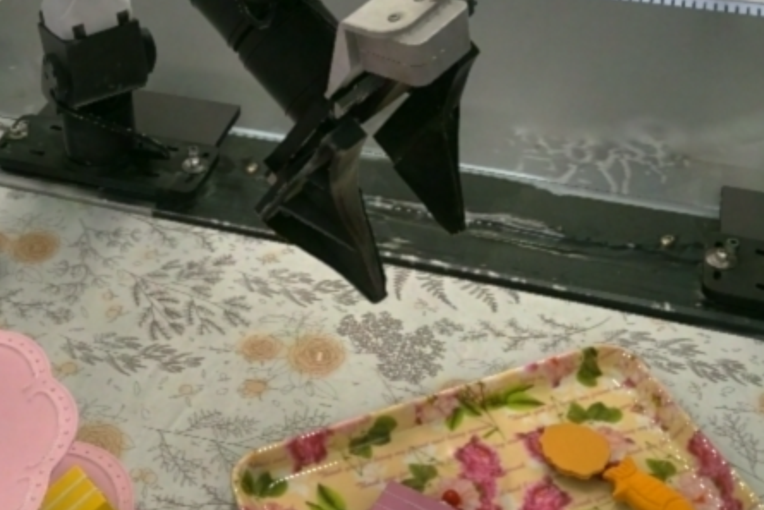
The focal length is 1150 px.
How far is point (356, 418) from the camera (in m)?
0.765
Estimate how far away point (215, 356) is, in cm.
83.8
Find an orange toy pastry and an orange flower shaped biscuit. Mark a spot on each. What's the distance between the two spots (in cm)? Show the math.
Orange toy pastry: at (644, 488), depth ≈ 70.8 cm
Orange flower shaped biscuit: at (558, 449), depth ≈ 73.9 cm
Difference across the image ≈ 4.8 cm
Depth difference = 73.9 - 70.8 = 3.1 cm
Distance = √(difference across the image² + depth difference²) = √(4.8² + 3.1²) = 5.7 cm
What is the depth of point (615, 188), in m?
0.977
